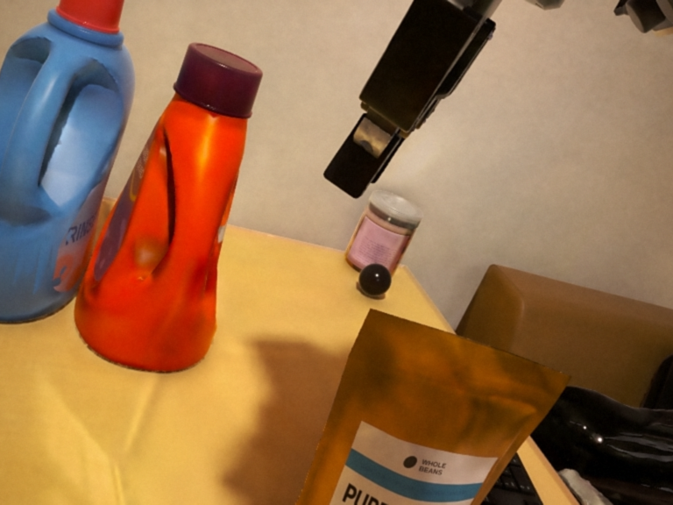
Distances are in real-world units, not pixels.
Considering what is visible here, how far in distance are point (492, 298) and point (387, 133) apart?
2.675ft

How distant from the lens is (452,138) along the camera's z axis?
1.07 metres

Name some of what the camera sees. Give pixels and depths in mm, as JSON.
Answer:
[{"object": "small black ball", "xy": [378, 276], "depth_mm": 954}, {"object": "blue detergent bottle", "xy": [52, 224], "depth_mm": 601}, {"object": "orange detergent bottle", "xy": [150, 271], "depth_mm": 621}, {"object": "brown paper pouch", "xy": [471, 400], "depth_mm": 464}]

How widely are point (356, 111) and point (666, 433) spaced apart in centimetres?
60.9

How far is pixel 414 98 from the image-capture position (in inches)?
11.24

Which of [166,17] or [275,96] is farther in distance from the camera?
[275,96]

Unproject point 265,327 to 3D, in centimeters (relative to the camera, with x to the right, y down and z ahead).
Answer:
(-8.2, 8.8, 79.5)

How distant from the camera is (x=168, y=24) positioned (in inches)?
34.14

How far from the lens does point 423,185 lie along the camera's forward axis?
3.601ft

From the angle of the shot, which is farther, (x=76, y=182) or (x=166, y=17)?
(x=166, y=17)

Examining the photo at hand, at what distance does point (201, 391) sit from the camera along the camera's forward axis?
650 mm

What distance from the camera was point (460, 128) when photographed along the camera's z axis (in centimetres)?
106.3

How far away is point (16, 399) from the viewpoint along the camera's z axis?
21.91 inches

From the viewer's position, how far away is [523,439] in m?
0.48

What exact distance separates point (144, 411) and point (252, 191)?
47.9 centimetres

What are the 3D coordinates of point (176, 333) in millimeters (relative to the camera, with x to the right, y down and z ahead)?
(-147, 75, 630)

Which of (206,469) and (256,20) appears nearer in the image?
(206,469)

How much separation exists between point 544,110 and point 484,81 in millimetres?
132
